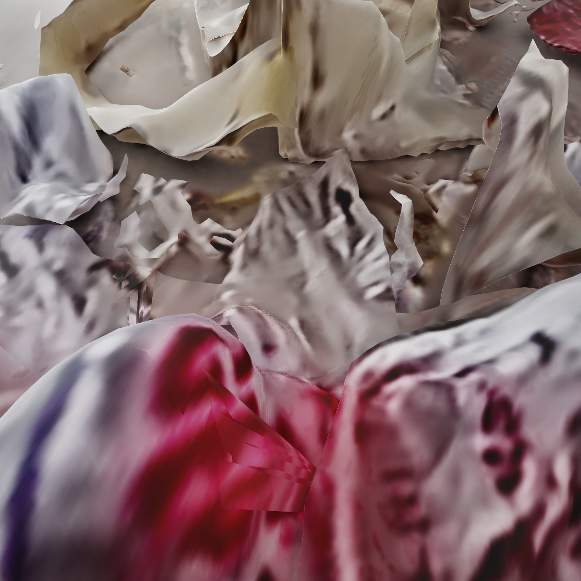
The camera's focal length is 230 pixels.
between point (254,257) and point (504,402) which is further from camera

point (254,257)

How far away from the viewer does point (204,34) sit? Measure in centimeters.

17.6

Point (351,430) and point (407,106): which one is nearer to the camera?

point (351,430)

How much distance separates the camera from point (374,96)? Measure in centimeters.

16.1

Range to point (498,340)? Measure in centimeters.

8.9

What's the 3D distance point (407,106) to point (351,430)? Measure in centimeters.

21.2

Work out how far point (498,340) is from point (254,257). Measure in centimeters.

12.1

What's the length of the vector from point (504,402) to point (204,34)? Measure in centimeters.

28.6

